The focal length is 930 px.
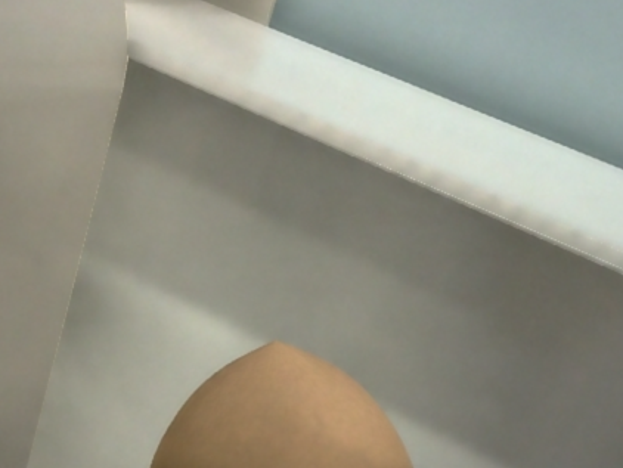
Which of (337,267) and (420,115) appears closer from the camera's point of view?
(420,115)

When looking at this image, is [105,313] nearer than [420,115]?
No

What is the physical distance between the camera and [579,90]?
19.1cm

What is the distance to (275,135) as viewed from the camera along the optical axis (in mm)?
207

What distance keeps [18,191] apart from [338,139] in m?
0.04

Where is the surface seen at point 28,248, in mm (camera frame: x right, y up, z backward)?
(-42, -2, -136)

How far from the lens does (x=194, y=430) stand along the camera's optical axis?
10.3 cm

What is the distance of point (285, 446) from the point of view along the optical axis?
0.323 ft

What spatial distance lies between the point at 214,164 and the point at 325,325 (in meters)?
0.04

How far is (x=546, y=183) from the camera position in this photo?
140 mm

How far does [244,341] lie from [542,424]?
0.231 ft

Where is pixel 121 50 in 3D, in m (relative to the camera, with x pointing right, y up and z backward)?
(-0.028, 0.027, -0.138)

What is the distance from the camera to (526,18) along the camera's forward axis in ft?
0.63

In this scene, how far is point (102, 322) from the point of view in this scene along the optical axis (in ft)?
0.78

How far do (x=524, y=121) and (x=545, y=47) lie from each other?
15 mm

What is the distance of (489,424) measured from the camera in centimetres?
19.9

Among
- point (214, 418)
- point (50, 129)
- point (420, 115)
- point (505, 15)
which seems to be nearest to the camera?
point (214, 418)

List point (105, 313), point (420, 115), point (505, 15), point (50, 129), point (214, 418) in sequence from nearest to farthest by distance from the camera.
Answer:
point (214, 418) → point (50, 129) → point (420, 115) → point (505, 15) → point (105, 313)

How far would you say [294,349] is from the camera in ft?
0.36

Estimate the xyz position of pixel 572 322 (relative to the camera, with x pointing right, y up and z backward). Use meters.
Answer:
(0.052, -0.018, -0.188)

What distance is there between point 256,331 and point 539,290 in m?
0.07

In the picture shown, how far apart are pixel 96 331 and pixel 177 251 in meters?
0.03

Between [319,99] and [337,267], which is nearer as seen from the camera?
[319,99]
